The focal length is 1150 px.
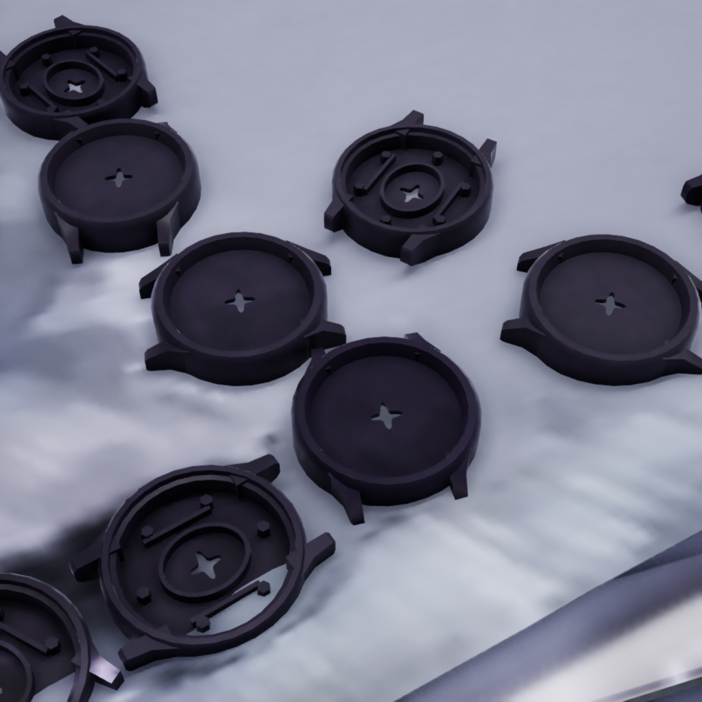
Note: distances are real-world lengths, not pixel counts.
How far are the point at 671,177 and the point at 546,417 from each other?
0.102m

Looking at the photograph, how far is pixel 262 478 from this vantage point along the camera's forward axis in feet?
0.915

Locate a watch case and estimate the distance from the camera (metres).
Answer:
[184, 296], 0.318 metres

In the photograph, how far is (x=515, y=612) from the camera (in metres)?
0.249

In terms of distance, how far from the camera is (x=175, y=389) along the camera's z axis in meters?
0.307

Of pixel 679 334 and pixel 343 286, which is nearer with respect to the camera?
pixel 679 334

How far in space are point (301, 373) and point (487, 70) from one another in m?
0.141

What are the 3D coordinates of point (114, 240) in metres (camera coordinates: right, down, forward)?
(-0.069, -0.032, 0.335)

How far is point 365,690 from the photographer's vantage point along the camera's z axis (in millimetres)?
238

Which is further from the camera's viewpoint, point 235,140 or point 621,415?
point 235,140

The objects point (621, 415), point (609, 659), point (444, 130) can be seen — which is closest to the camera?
point (609, 659)

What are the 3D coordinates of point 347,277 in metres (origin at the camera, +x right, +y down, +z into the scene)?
(-0.001, -0.021, 0.332)

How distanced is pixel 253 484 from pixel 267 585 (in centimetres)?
2.6

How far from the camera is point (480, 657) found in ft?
0.872

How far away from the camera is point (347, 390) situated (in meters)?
0.298

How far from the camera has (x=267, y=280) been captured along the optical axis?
32.2cm

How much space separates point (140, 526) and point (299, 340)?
0.065 m

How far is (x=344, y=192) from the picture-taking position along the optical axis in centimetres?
34.0
